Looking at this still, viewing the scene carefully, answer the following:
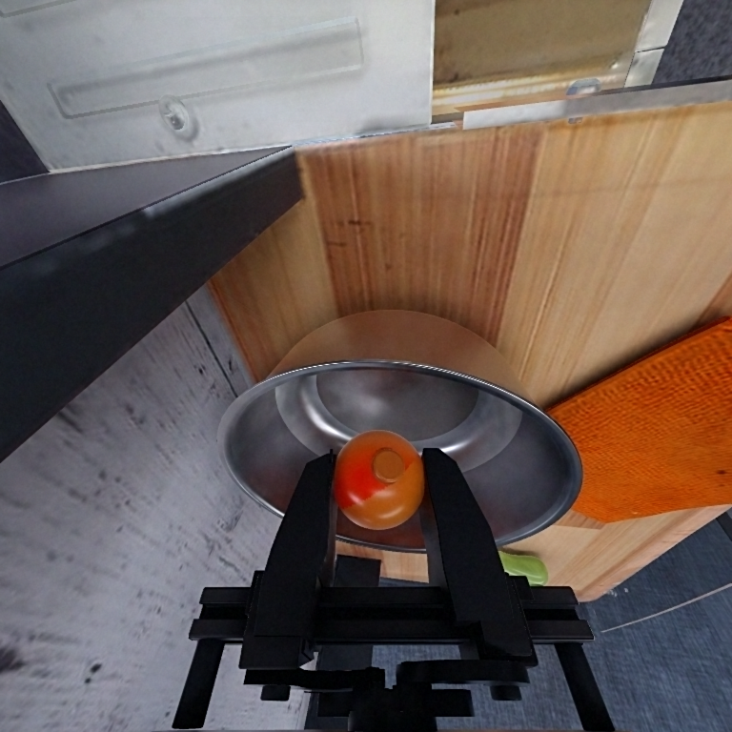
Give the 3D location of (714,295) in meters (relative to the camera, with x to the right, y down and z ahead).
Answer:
(0.108, -0.022, 0.095)

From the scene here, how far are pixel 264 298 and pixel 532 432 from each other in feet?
0.370

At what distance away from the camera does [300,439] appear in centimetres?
15.3

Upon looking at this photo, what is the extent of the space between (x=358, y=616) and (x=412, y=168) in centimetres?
12.1

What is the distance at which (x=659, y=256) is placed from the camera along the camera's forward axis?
0.294 feet

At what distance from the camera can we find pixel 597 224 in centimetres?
8.6

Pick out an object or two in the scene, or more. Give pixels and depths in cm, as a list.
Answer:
- orange carrot (371, 467): 9.5 cm

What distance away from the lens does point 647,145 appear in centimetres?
7.4

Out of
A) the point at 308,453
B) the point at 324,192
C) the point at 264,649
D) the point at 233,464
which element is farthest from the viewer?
the point at 308,453

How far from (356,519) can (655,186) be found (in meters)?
0.124

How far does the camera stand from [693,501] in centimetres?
14.7

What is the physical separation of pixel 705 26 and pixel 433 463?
0.760 metres

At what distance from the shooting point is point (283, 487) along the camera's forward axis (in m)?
0.139

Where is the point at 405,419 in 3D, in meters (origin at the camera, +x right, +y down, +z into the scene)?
(0.020, 0.027, 0.153)

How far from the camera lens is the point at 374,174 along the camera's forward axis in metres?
0.086

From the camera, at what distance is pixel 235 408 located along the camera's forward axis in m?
0.086

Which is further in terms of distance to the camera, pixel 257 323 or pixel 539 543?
pixel 539 543

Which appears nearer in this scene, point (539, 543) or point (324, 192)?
point (324, 192)
